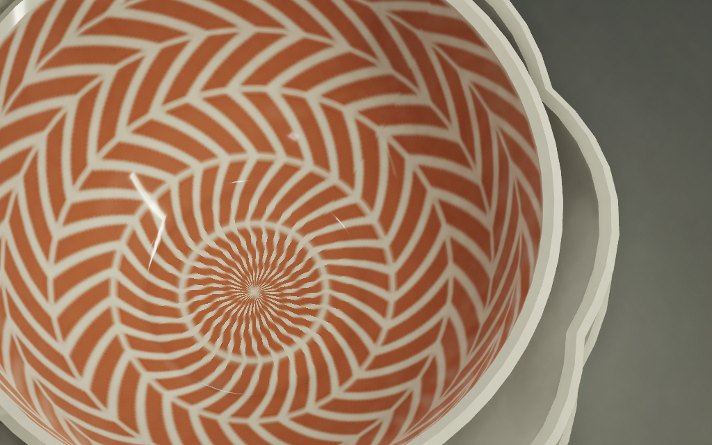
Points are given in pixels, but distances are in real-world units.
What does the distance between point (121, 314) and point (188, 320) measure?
0.045 feet

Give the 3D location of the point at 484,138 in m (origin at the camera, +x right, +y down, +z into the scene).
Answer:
(0.025, -0.016, 0.333)

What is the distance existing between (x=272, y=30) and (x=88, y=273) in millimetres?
61

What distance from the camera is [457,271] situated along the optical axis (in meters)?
0.34

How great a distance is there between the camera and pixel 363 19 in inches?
13.40

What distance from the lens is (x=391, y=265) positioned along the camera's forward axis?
0.35 metres

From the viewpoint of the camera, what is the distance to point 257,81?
1.174 ft

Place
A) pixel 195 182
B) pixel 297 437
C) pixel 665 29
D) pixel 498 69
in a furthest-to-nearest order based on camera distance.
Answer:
pixel 665 29 > pixel 195 182 > pixel 297 437 > pixel 498 69

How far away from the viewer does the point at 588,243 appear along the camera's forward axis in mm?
325

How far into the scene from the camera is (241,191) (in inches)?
14.34

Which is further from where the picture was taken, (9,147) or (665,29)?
(665,29)

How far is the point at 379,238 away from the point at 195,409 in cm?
5.2

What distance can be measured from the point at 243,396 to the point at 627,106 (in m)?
0.12

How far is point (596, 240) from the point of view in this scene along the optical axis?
1.055ft

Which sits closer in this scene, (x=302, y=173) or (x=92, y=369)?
(x=92, y=369)

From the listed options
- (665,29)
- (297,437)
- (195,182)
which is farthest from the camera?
(665,29)

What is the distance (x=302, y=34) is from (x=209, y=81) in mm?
22

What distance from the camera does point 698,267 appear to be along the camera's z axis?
0.39 meters

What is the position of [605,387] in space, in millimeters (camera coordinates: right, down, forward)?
(55, 36, 379)

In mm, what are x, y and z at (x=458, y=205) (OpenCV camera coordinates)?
(20, -3, 345)

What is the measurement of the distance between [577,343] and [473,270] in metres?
0.03

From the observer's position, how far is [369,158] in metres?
0.36
